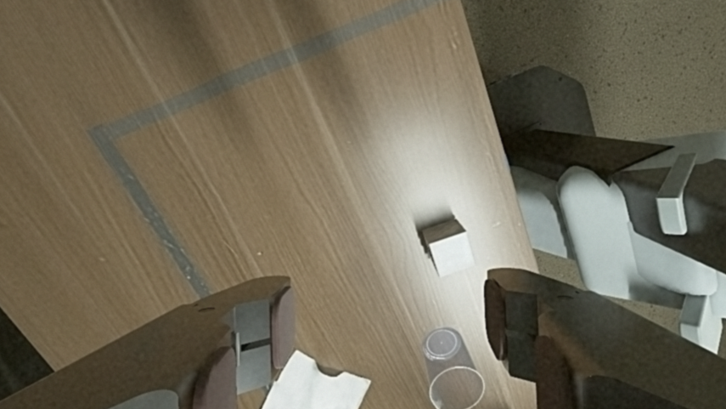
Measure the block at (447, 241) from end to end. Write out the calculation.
Real span ≈ 7.0 cm
Opposite edges: (441, 223), (457, 271)
Apparent span = √((457 − 441)² + (271 − 223)²) = 51 px
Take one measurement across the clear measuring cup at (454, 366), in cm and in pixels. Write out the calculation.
Real span ≈ 6.8 cm
Opposite edges: (428, 380), (471, 358)
Apparent span = √((471 − 428)² + (380 − 358)²) = 48 px
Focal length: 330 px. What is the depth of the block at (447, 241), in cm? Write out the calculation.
Depth = focal length × real span / apparent span = 330 × 7.0 / 51 = 45.3 cm
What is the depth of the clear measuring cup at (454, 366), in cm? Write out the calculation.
Depth = focal length × real span / apparent span = 330 × 6.8 / 48 = 46.8 cm
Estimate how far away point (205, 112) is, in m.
0.416
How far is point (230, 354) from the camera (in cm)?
8.9
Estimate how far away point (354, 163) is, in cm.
44.9
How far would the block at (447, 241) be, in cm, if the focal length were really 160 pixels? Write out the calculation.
Depth = focal length × real span / apparent span = 160 × 7.0 / 51 = 22.0 cm
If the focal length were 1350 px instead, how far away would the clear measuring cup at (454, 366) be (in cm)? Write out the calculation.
Depth = focal length × real span / apparent span = 1350 × 6.8 / 48 = 191.2 cm
